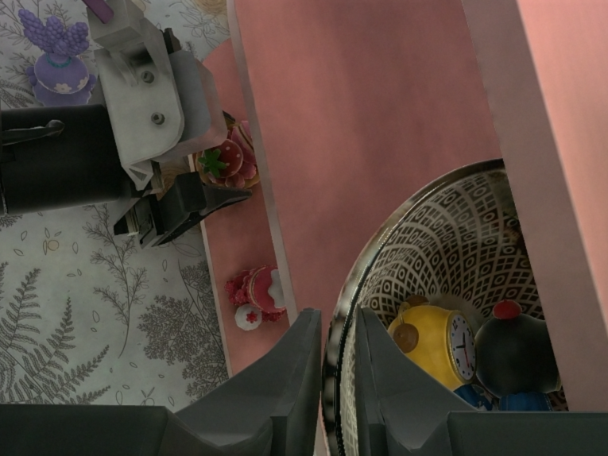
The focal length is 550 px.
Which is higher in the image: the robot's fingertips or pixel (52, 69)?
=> pixel (52, 69)
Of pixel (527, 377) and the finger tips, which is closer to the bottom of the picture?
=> pixel (527, 377)
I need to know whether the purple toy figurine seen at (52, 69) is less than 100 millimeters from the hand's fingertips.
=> no
